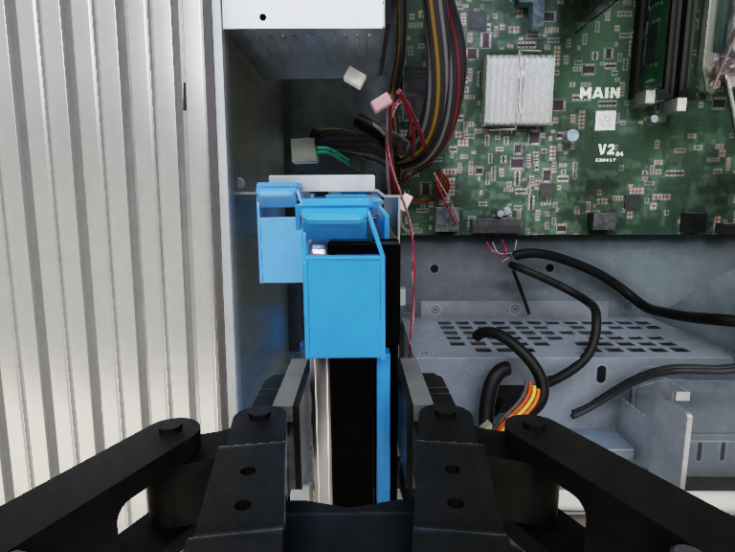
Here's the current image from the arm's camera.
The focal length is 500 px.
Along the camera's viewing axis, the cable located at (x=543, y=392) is 24.2 cm out.
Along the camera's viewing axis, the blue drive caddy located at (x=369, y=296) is 12.6 cm out.
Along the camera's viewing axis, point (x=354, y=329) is 12.7 cm out.
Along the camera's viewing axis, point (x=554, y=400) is 28.0 cm out.
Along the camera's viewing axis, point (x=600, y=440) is 26.8 cm out.
